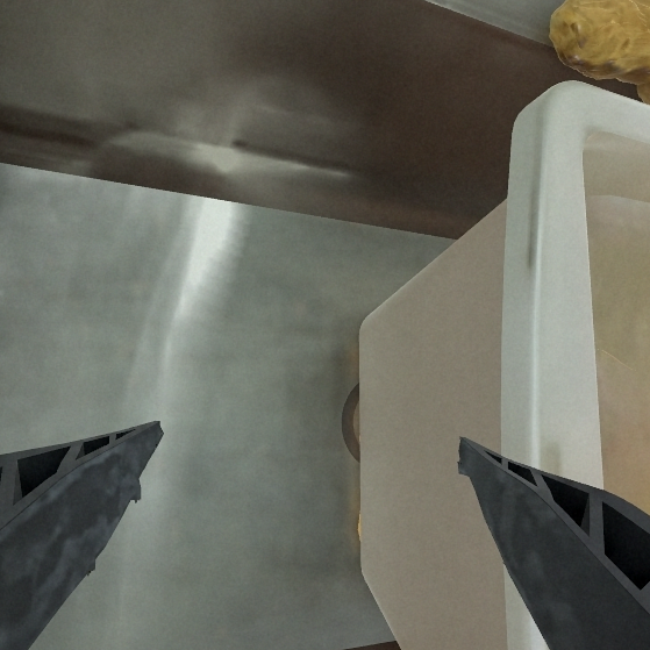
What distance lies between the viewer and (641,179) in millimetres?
208

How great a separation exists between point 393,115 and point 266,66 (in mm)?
102

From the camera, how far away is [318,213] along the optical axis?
18.24 inches

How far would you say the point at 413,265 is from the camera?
49.2 centimetres

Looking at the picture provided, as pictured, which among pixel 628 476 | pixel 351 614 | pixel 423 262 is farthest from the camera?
pixel 423 262

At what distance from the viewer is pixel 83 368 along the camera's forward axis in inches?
14.87

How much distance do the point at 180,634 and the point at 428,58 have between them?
502 millimetres

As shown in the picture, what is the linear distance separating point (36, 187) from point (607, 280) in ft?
1.464

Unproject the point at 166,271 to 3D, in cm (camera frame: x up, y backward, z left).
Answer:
(5.2, -40.9, 15.2)

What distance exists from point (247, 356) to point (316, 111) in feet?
0.752

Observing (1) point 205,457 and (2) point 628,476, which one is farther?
(1) point 205,457

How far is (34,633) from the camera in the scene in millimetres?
69

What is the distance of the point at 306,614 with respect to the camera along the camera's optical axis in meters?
0.408

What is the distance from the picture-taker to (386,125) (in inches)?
13.44

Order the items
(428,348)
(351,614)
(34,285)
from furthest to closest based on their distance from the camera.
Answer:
(351,614), (34,285), (428,348)

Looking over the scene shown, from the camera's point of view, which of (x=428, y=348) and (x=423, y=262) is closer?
(x=428, y=348)

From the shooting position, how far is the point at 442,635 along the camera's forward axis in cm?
25.4

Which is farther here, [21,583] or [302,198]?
[302,198]

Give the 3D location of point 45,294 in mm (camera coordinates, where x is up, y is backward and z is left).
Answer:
(27, -376, 246)

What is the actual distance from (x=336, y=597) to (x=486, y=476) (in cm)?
40.2

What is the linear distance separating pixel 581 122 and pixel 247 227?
32.7 centimetres

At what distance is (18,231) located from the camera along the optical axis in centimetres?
37.6

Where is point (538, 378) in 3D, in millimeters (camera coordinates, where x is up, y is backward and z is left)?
(-19, -146, -76)
